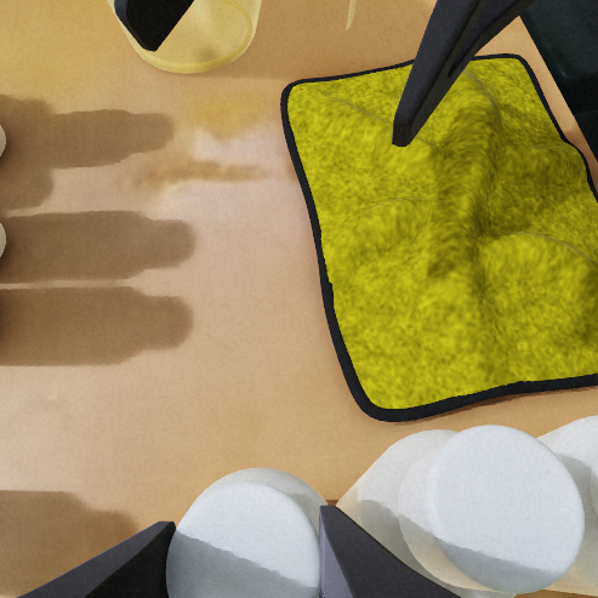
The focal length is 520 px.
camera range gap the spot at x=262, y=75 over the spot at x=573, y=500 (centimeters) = 22
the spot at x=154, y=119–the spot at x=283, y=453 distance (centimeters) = 19
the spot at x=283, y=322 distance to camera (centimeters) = 24
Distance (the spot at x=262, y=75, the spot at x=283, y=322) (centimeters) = 15
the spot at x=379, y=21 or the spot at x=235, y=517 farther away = spot at x=379, y=21
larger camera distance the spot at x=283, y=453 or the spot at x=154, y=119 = spot at x=154, y=119
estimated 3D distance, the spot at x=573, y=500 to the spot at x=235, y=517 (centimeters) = 5
